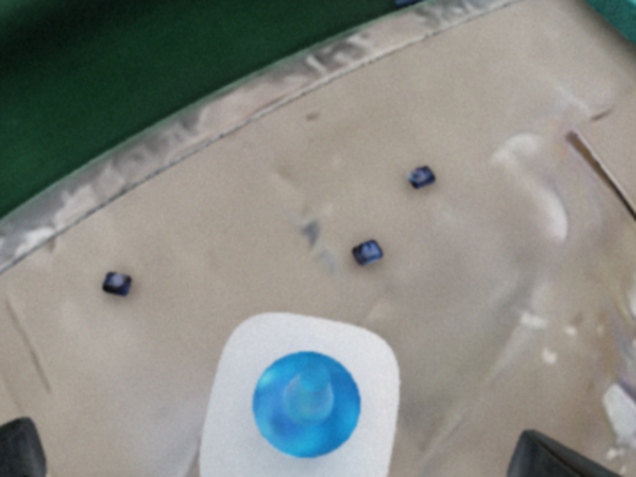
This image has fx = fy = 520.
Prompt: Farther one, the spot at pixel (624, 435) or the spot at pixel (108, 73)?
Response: The spot at pixel (108, 73)

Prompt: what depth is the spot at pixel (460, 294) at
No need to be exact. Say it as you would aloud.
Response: Thirty-three centimetres

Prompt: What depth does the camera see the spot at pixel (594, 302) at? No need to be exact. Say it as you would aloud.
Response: Thirty-three centimetres

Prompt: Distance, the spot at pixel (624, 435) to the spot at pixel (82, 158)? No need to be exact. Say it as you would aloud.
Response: Forty-four centimetres

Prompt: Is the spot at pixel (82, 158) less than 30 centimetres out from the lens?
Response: No

